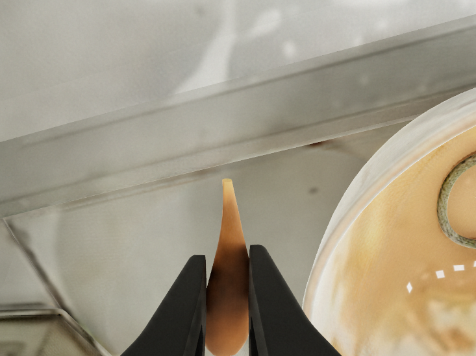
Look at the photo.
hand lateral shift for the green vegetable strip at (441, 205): 9.3 centimetres right
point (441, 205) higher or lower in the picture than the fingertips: higher
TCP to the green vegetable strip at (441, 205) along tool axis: 9.4 centimetres
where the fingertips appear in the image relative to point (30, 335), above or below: above
